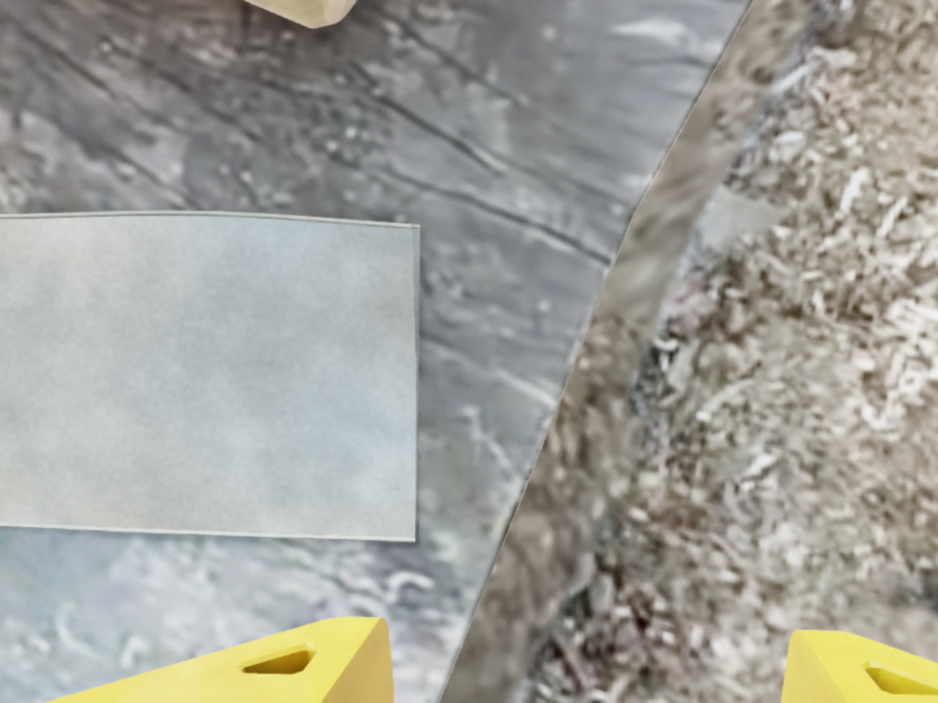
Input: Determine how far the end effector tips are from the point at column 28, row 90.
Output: 17.9 centimetres
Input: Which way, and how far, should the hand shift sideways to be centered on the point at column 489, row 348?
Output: Left by 2.1 centimetres
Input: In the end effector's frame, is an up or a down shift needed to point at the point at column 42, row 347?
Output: Down
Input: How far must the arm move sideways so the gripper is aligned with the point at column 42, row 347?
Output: Left by 11.7 centimetres
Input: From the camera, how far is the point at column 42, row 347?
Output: 20.1 centimetres
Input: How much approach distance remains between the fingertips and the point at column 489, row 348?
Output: 10.8 centimetres
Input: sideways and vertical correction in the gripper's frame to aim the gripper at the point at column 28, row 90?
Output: Left by 12.0 centimetres, then up by 2.9 centimetres
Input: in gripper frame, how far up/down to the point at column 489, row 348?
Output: Down by 2.0 centimetres
